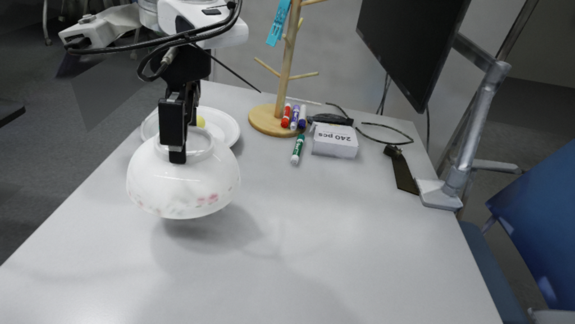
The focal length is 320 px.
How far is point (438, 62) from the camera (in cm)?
65.0
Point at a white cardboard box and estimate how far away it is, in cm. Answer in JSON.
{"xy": [341, 148], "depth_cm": 79.6}
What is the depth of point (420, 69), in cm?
71.7
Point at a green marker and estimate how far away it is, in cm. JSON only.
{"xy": [295, 160], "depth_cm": 75.1}
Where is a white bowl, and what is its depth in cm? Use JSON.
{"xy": [157, 178], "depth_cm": 44.0}
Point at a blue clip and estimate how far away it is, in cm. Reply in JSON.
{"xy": [279, 13], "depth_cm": 73.8}
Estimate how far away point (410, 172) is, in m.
0.809
